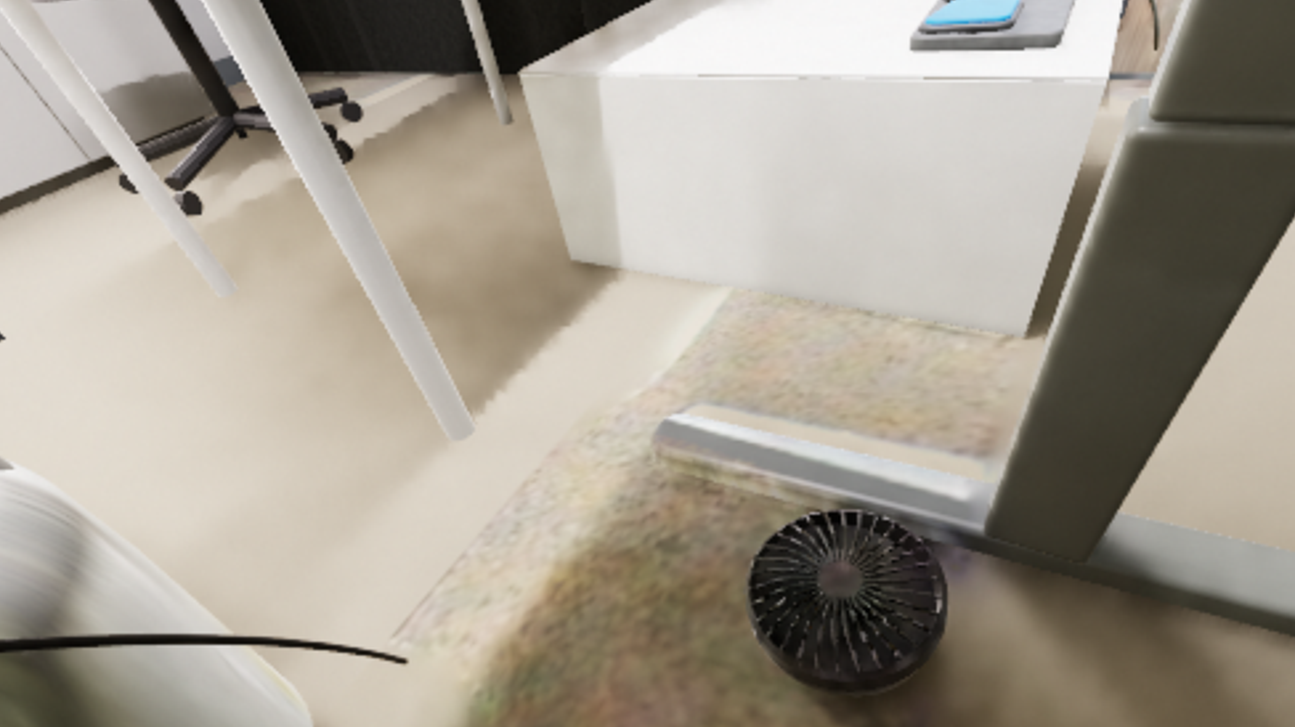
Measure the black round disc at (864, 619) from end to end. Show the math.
Actual size ≈ 15.6 cm
Edge pixels: (776, 530), (916, 671)
Size in the image = √((916 − 776)² + (671 − 530)²) = 199 px
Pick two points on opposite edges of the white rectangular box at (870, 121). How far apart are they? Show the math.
Actual size ≈ 68.5 cm
Edge pixels: (531, 63), (1082, 158)
Size in the image = √((1082 − 531)² + (158 − 63)²) = 559 px
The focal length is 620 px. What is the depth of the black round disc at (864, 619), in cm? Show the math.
Depth = focal length × actual size ÷ size in the image = 620 × 15.6 ÷ 199 = 48.6 cm
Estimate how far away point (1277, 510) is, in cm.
55.2
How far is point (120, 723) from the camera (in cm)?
29.5
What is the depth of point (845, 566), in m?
0.50
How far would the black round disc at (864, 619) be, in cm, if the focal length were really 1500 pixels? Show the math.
Depth = focal length × actual size ÷ size in the image = 1500 × 15.6 ÷ 199 = 117.6 cm
